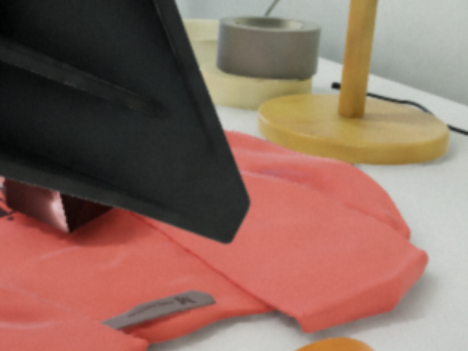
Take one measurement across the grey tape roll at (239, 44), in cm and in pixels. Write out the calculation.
True span ≈ 10.0 cm
Edge pixels: (217, 44), (319, 51)
Apparent span = √((319 - 217)² + (51 - 44)²) = 102 px
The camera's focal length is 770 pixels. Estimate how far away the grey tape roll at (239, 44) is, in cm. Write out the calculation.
Distance from the camera = focal length × true span / apparent span = 770 × 10.0 / 102 = 75.5 cm
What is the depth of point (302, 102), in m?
0.700
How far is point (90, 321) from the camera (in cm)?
33.0
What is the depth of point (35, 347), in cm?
30.0
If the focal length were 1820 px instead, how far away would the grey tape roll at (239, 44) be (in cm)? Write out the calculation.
Distance from the camera = focal length × true span / apparent span = 1820 × 10.0 / 102 = 178.4 cm
